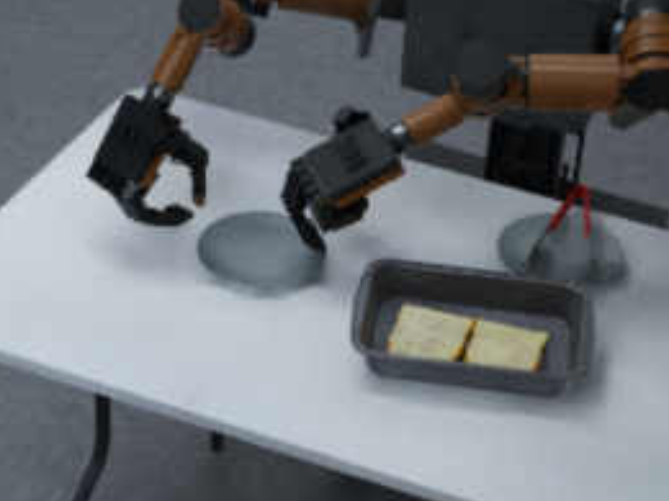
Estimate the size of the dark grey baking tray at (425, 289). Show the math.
True span ≈ 35.9 cm
Opposite edges: (352, 313), (593, 343)
Span in the image = sqrt((593 - 352)^2 + (343 - 313)^2) = 243 px
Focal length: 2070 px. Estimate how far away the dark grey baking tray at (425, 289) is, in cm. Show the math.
Depth = focal length * true span / span in the image = 2070 * 35.9 / 243 = 305.8 cm
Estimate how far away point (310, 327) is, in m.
3.12
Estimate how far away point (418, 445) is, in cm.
292.0
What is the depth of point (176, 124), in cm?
310.7
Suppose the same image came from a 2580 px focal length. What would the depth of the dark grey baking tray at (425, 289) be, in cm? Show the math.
Depth = focal length * true span / span in the image = 2580 * 35.9 / 243 = 381.2 cm
